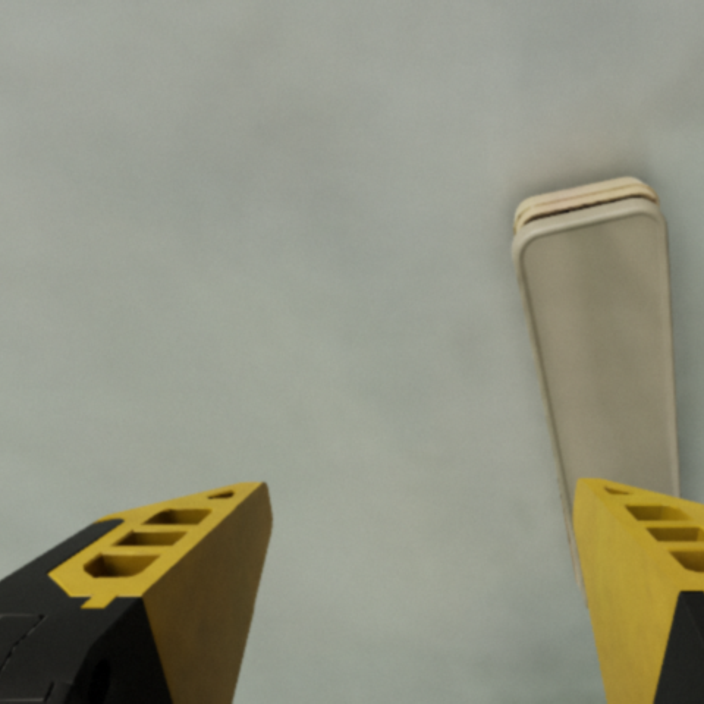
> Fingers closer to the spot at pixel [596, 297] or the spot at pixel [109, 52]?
the spot at pixel [596, 297]
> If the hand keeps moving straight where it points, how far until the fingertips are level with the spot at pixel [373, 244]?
roughly 12.9 cm
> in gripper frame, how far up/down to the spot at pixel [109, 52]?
up by 9.7 cm
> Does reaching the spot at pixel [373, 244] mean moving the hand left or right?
left
